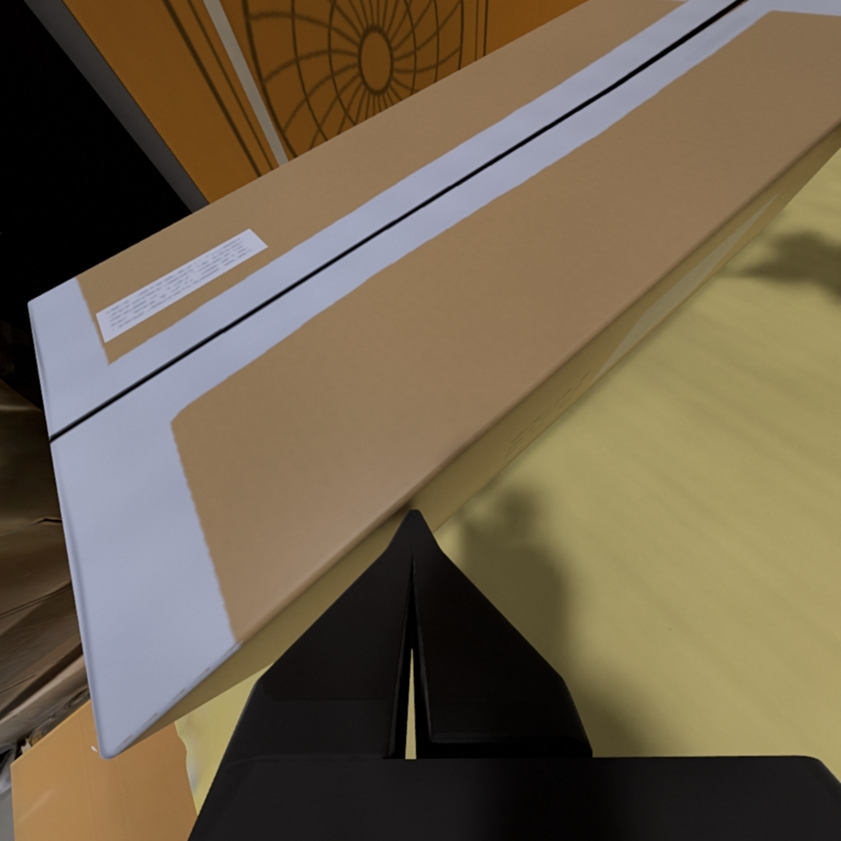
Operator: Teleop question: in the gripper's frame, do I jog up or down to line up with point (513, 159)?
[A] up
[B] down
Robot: A
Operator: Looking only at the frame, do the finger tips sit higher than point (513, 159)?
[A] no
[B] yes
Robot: A
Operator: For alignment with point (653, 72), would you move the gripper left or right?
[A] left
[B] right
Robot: B
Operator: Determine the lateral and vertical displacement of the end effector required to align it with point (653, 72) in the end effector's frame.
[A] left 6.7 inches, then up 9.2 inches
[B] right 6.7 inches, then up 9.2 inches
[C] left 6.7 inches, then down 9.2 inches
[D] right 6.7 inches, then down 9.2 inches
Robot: B
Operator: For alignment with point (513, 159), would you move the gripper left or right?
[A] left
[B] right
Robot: B
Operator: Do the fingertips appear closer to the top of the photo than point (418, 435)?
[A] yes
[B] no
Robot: B
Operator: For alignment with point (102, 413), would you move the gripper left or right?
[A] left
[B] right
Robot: A
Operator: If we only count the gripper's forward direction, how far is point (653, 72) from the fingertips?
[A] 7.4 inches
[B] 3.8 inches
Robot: A
